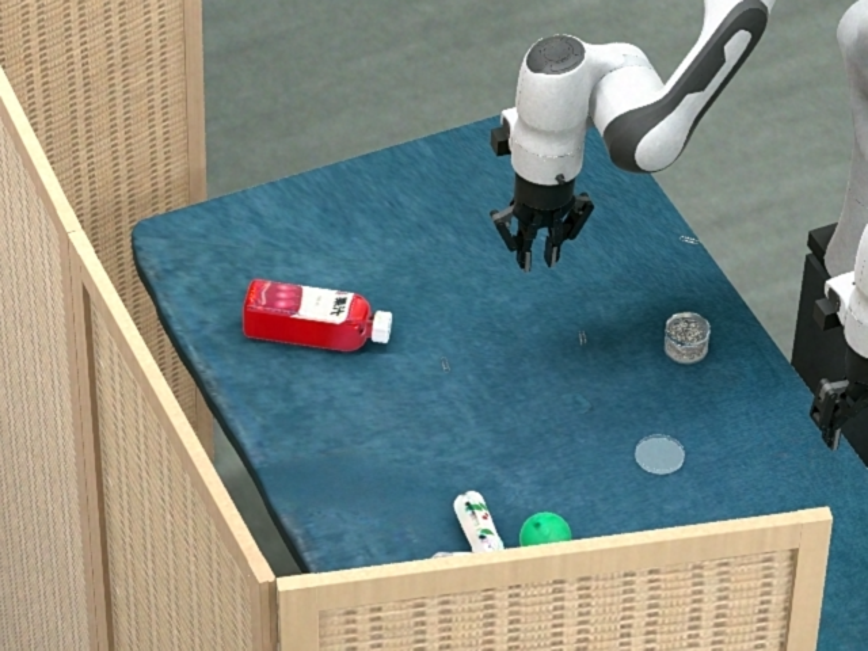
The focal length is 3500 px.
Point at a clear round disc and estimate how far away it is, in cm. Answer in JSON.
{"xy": [659, 446], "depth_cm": 444.8}
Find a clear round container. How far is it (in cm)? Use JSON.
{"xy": [689, 349], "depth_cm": 453.4}
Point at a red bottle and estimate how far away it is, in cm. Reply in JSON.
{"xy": [286, 304], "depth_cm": 452.7}
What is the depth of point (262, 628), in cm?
306.1
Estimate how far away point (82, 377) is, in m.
3.44
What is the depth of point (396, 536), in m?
4.33
